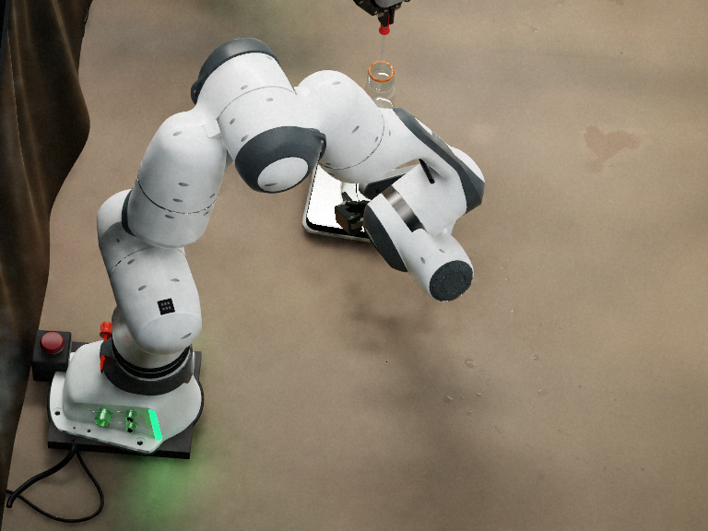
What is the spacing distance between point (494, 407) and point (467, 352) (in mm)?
104

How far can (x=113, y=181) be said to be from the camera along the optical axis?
4.007 m

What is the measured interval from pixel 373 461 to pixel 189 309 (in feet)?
1.571

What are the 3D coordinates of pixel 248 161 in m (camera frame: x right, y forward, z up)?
(-0.134, 3.203, 0.132)

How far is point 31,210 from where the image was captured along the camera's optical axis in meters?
3.714

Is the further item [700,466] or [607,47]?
[607,47]

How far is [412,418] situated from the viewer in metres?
3.781

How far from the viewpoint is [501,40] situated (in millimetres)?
4208

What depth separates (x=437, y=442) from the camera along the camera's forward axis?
3.760 metres

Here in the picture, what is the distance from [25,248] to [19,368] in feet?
0.590

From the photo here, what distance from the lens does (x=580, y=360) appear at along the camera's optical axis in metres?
3.853

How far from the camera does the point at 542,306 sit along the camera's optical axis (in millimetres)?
3907

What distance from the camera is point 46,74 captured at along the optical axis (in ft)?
12.572

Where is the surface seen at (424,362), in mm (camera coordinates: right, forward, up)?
(108, 3838, -148)

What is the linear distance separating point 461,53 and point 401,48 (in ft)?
0.328

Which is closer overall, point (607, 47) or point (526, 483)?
point (526, 483)

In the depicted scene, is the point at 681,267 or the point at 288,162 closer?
the point at 288,162
